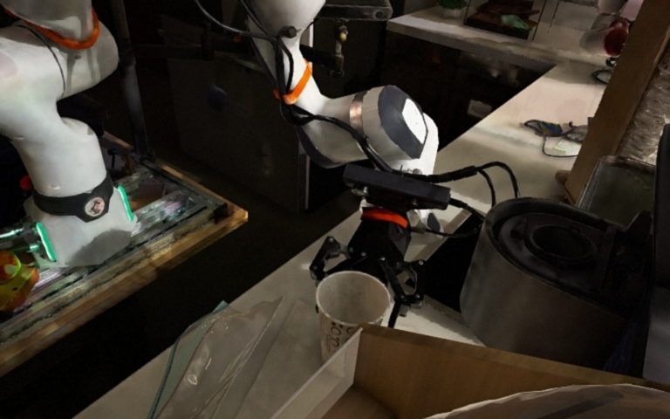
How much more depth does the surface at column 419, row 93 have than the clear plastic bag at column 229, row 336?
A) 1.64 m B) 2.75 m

A) 1.64 m

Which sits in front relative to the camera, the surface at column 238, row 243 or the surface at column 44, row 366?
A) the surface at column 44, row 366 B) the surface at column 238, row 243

A) the surface at column 44, row 366

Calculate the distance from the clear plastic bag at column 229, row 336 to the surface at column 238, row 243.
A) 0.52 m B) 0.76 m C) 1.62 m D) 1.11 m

C) 1.62 m

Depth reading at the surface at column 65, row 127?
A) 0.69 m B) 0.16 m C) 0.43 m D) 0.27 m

A) 0.69 m

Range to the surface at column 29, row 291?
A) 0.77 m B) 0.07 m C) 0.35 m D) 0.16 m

A) 0.77 m

